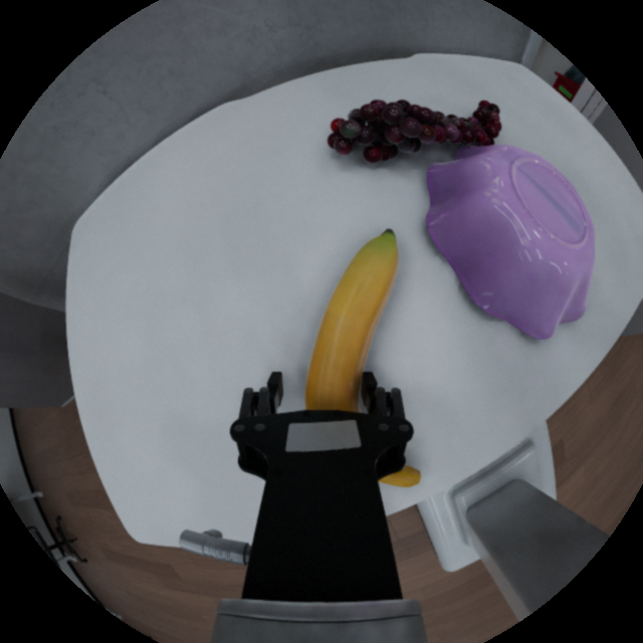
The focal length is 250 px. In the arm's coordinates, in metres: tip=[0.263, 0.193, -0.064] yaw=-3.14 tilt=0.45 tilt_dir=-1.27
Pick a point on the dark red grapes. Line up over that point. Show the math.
Dark red grapes: pixel (407, 125)
Where the gripper would land: (324, 383)
Offset right in the picture: about 0.078 m
Offset up in the picture: about 0.205 m
Picture right, in the arm's axes = (cos(yaw), sin(yaw)) = (cos(-3.14), sin(-3.14)) = (-1.000, -0.002)
Picture up, in the arm's axes = (-sin(yaw), cos(yaw)) = (0.002, -1.000)
Move = offset right * picture right + offset up * picture up = 0.078 * (-1.000, -0.002) + 0.205 * (0.002, -1.000) = (-0.078, -0.205) m
Goal = tip + move = (0.263, 0.193) + (-0.078, -0.205) = (0.185, -0.012) m
Distance to move = sqrt((-0.078)^2 + (-0.205)^2) = 0.219 m
Lined up already (within 0.02 m)? 0.219 >= 0.02, so no
